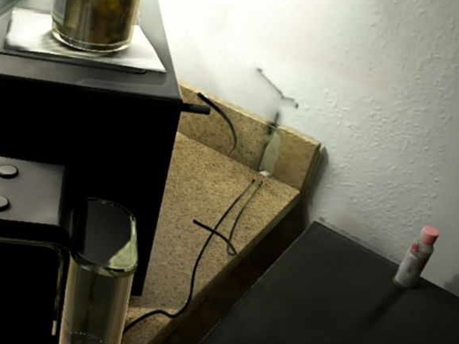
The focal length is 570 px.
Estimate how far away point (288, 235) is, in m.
1.095
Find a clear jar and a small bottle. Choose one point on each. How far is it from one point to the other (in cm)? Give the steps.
Clear jar: pixel (107, 11), depth ≈ 59.9 cm
Small bottle: pixel (413, 266), depth ≈ 86.6 cm
Difference across the image ≈ 54.2 cm
Depth difference = 86.6 − 59.9 = 26.7 cm
Straight-line distance = √(difference across the image² + depth difference²) = √(54.2² + 26.7²) = 60.4 cm
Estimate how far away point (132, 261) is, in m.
0.501
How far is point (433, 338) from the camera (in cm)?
80.5
